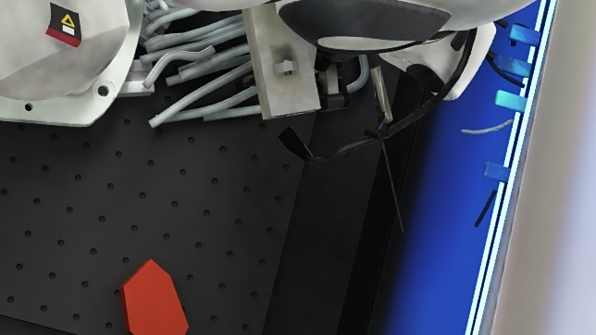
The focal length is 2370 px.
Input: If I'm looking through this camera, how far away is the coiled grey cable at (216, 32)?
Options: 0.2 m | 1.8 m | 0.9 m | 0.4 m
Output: 1.8 m
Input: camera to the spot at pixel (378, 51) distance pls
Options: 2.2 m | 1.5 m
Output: 1.5 m
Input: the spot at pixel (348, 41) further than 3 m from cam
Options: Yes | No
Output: No
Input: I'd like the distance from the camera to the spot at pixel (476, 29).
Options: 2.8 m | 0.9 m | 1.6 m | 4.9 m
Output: 1.6 m
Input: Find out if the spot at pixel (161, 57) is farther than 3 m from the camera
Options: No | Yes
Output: No
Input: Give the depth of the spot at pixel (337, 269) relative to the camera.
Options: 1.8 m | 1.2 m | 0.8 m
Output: 1.8 m
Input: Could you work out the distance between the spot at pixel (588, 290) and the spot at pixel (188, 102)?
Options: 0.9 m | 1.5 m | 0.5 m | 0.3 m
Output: 0.3 m
